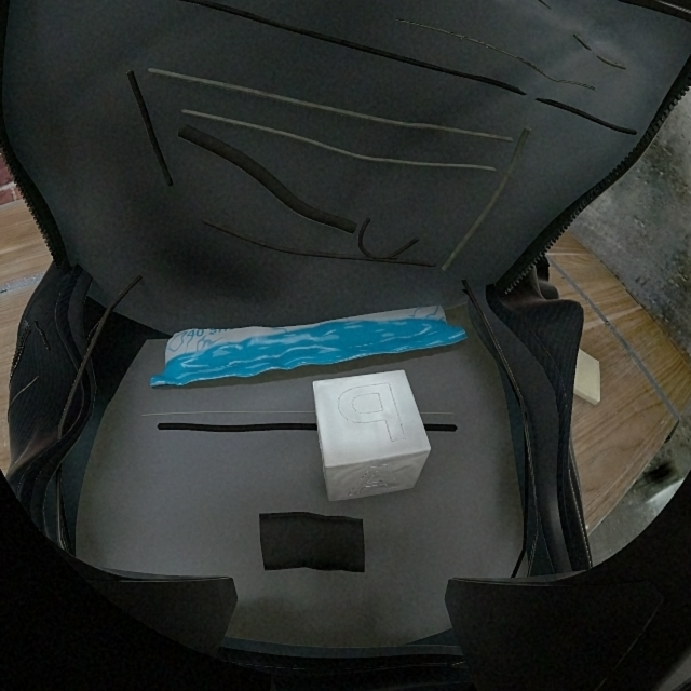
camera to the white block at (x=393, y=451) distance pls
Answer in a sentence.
The distance from the camera to the white block at (x=393, y=451) is 16.3 cm.
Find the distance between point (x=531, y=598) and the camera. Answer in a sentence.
The image puts point (x=531, y=598) at a depth of 5.1 cm.
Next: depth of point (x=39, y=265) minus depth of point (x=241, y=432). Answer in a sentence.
The distance from the camera to point (x=39, y=265) exceeds that to point (x=241, y=432) by 11.1 cm.
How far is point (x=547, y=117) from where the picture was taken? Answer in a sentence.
Measured from the camera, point (x=547, y=117) is 10.5 cm away.
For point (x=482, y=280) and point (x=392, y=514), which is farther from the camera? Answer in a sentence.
Depth comparison of point (x=482, y=280) and point (x=392, y=514): the farther is point (x=482, y=280).
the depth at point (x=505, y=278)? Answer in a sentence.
Looking through the camera, point (x=505, y=278) is about 22.2 cm away.
